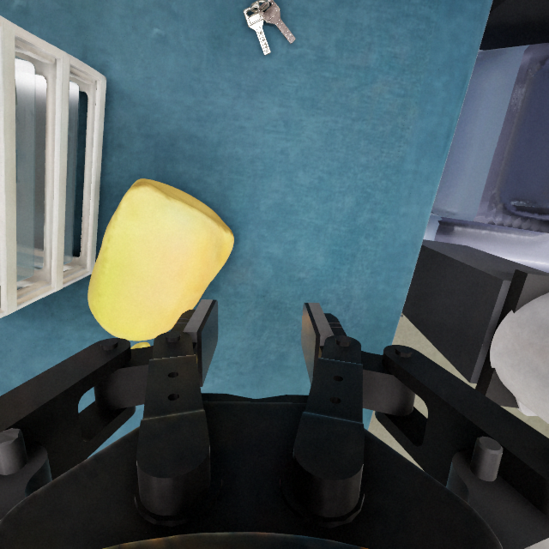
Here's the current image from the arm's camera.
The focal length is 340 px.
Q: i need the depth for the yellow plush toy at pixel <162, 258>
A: 306 mm.
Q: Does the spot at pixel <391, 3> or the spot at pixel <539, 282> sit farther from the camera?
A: The spot at pixel <539, 282>.
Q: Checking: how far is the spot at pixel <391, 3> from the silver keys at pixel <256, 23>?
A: 132 mm.
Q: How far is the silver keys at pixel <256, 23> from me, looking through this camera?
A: 332 mm.
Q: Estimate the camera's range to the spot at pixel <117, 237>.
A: 297 mm.
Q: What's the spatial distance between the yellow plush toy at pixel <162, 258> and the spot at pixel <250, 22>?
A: 244 mm.
